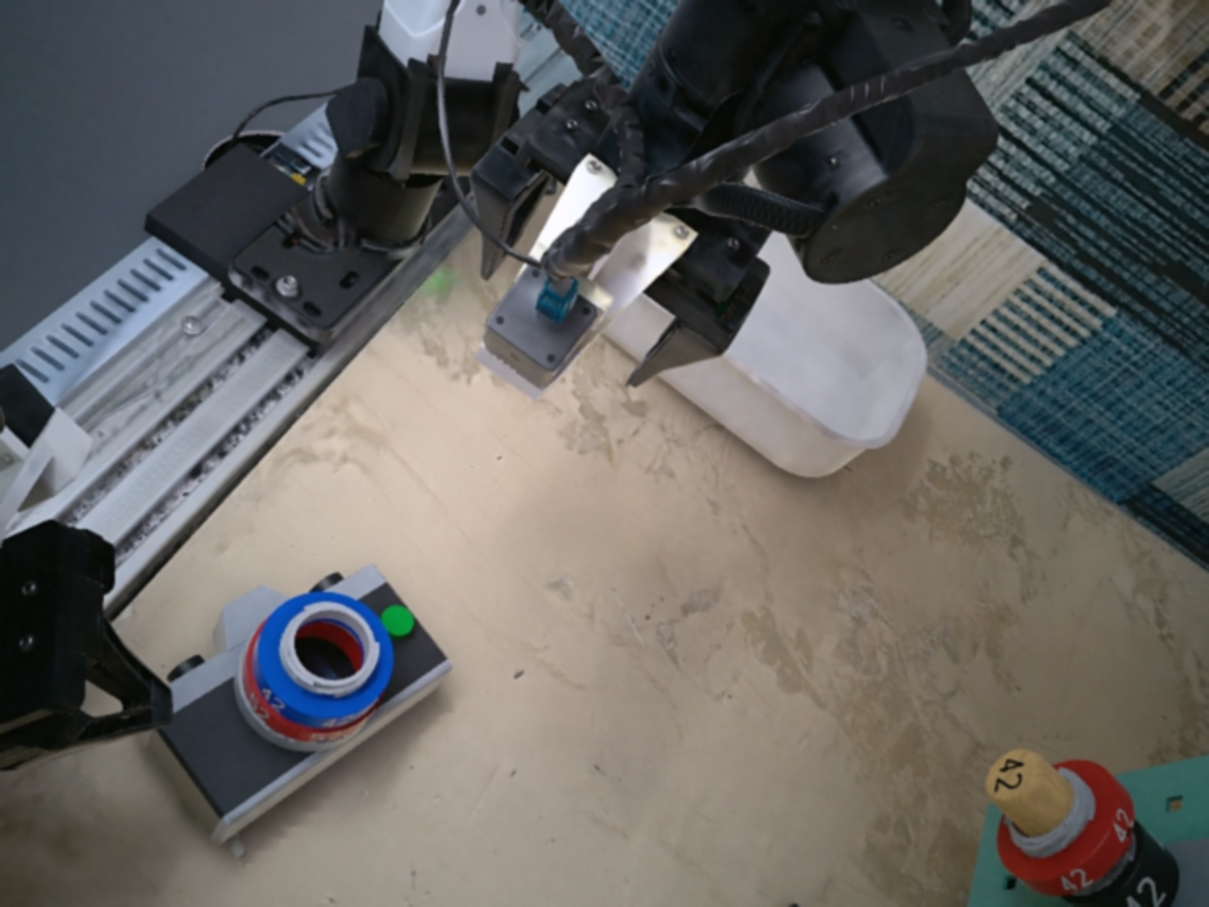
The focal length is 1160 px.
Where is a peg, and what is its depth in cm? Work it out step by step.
Pixel: (1031, 791)
Edges: (1006, 815), (1052, 766)
Apparent span = sqrt((1052 - 1006)**2 + (815 - 766)**2) = 67 px
True span ~ 3.0 cm
Depth = focal length * true span / apparent span = 1160 * 3.0 / 67 = 51.9 cm
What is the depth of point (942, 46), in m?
0.364
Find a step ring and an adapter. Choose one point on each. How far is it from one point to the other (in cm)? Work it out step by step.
Step ring: pixel (292, 695), depth ~ 49.5 cm
Adapter: pixel (1101, 830), depth ~ 50.0 cm
Difference across the image ~ 35.4 cm
Depth difference = 50.0 - 49.5 = 0.5 cm
Total distance = sqrt(difference across the image**2 + depth difference**2) = sqrt(35.4**2 + 0.5**2) = 35.4 cm
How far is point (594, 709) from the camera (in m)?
0.631
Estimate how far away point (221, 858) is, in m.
0.512
